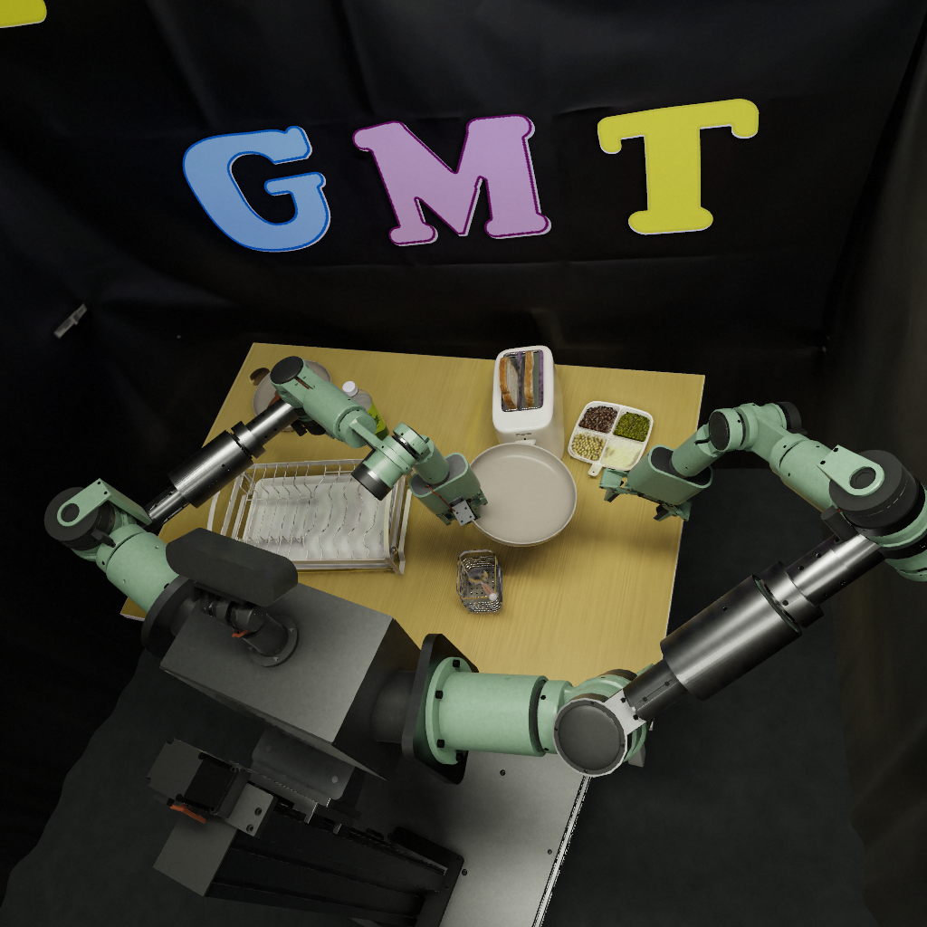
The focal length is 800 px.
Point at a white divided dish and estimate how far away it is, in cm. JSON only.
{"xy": [620, 410], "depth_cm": 178.0}
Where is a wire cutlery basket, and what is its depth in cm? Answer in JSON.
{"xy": [481, 600], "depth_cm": 163.0}
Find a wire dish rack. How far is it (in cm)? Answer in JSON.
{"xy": [388, 542], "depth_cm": 163.6}
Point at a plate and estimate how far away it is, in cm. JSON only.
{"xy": [527, 498], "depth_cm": 147.4}
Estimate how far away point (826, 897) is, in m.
1.862
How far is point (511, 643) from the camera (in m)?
1.582
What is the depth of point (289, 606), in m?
1.033
